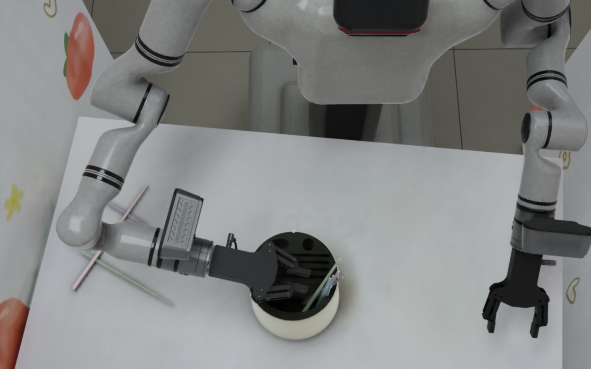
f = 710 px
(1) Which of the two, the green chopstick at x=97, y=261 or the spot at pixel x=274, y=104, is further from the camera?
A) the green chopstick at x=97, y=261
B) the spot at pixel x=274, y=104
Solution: B
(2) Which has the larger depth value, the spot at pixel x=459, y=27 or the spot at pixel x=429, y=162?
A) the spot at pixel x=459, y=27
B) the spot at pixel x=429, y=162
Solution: B
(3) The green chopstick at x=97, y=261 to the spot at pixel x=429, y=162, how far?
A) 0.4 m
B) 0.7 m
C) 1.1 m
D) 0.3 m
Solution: B
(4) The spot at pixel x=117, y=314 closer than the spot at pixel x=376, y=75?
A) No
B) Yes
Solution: A
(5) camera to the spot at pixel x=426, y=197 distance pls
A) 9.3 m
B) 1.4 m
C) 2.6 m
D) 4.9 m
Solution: B
